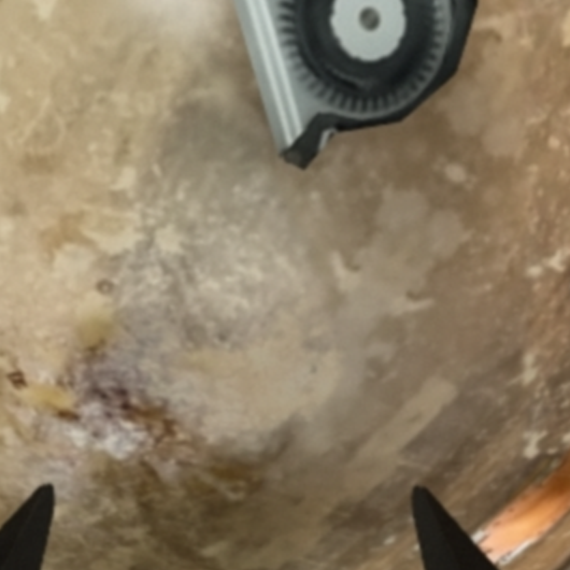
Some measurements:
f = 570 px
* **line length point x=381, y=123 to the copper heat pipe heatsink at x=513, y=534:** 179 millimetres
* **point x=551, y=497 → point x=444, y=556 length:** 144 millimetres
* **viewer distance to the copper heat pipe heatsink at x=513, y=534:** 209 millimetres
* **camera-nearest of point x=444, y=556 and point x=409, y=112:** point x=444, y=556
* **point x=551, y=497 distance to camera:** 200 millimetres
